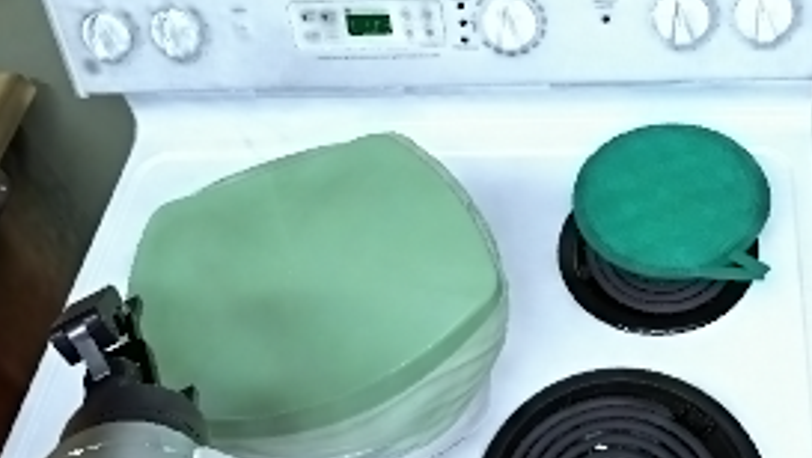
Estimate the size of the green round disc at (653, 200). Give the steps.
Physical size ≈ 19.2 cm
Endpoints: (571, 200), (769, 200)
Size in the image = 769 − 571 = 198 px
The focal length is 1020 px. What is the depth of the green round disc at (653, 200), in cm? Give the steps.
Depth = focal length × physical size ÷ size in the image = 1020 × 19.2 ÷ 198 = 98.9 cm
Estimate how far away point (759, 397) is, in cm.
88.5
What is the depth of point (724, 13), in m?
0.925
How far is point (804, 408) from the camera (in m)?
0.872
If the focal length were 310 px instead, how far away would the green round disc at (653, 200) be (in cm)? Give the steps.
Depth = focal length × physical size ÷ size in the image = 310 × 19.2 ÷ 198 = 30.1 cm
